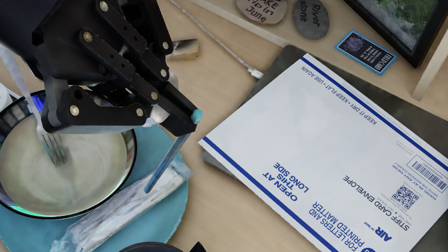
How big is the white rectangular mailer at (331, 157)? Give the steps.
True size ≈ 31.6 cm
Edges: (258, 92), (421, 238)
Apparent size = √((421 - 258)² + (238 - 92)²) = 219 px
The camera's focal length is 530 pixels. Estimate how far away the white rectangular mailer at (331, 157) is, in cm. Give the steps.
Depth = focal length · true size / apparent size = 530 · 31.6 / 219 = 76.5 cm
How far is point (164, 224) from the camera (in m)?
0.715
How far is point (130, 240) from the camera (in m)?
0.709
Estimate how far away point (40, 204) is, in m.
0.708
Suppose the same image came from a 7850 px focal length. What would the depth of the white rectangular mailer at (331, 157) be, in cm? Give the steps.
Depth = focal length · true size / apparent size = 7850 · 31.6 / 219 = 1132.7 cm
